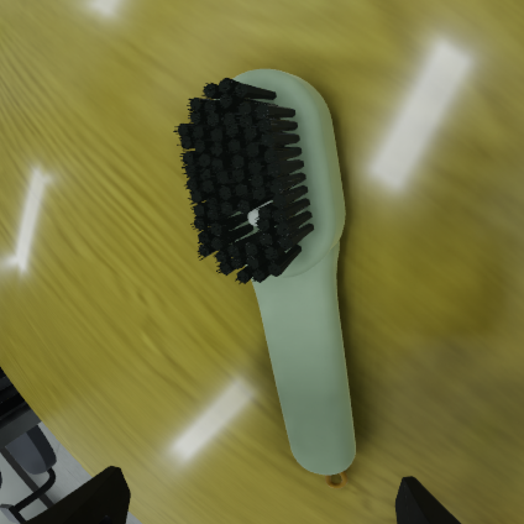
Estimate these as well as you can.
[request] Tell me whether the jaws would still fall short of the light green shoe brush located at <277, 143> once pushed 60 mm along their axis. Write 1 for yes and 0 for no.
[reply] 0
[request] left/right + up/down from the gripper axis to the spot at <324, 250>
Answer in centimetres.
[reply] Right 1.9 cm; up 5.7 cm
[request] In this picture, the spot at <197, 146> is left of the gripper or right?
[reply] Left
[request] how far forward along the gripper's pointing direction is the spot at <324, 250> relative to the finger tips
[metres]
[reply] 0.044 m
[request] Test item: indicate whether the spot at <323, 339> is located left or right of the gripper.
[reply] Right
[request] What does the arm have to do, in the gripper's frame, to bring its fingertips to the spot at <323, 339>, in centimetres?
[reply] Right 2.0 cm; up 2.5 cm; forward 4.5 cm
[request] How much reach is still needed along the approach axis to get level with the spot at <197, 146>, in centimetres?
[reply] 3.7 cm
